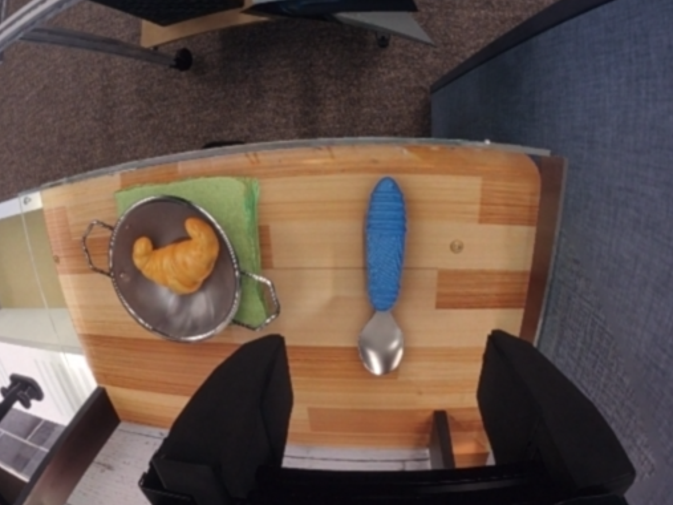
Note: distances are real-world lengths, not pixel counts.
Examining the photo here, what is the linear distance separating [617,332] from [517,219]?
0.307ft

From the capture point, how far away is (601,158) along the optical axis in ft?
0.554

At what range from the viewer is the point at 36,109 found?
29.65 inches

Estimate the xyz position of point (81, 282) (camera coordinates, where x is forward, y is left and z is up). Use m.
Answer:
(0.263, 0.224, -0.018)

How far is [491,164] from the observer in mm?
199

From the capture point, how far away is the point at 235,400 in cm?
6.7

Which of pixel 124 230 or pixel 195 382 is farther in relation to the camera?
pixel 195 382

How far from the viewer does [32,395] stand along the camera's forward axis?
1.016ft

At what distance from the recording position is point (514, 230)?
0.685ft

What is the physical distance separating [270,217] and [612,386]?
9.22 inches

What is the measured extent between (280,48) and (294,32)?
0.140 feet

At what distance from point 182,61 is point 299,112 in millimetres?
277

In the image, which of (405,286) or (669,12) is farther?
(405,286)

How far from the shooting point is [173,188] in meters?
0.220

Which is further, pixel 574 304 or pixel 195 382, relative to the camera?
pixel 195 382

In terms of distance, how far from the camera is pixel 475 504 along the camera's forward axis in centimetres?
4.7

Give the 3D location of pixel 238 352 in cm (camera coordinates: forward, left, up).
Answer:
(8.5, 2.5, -2.4)
